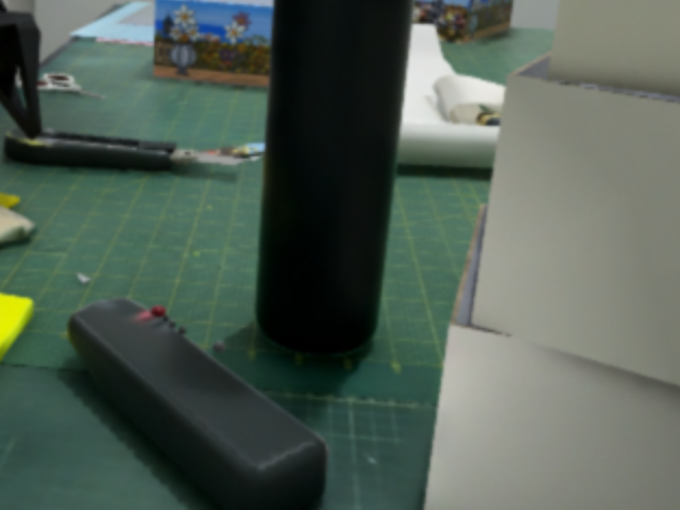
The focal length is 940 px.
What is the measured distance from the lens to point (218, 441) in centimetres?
38.6

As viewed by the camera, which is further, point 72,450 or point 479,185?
point 479,185

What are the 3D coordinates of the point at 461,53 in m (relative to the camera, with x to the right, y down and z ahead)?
(0.172, -0.288, 1.349)

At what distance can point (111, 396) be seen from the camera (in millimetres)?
445

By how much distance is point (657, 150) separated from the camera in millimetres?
307

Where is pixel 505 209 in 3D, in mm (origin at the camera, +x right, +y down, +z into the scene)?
(57, -16, 335)

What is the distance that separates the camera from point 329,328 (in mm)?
499

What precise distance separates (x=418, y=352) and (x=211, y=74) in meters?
0.62

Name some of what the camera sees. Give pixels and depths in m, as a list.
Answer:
- grey black utility knife [46, 146]: 0.743 m
- blue printed box [205, 20]: 1.038 m
- black bottle [311, 92]: 0.450 m
- curled white strip [472, 90]: 0.994 m

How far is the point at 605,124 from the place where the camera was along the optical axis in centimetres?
31.1

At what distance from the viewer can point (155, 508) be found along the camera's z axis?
38.6 centimetres

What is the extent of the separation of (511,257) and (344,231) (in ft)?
0.49

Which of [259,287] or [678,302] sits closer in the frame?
[678,302]

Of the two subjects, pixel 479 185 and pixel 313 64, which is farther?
pixel 479 185

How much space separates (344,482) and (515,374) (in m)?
0.10

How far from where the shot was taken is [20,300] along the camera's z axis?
0.51 m

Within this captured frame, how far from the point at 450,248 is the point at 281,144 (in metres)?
0.23

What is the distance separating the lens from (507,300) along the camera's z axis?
0.35 metres
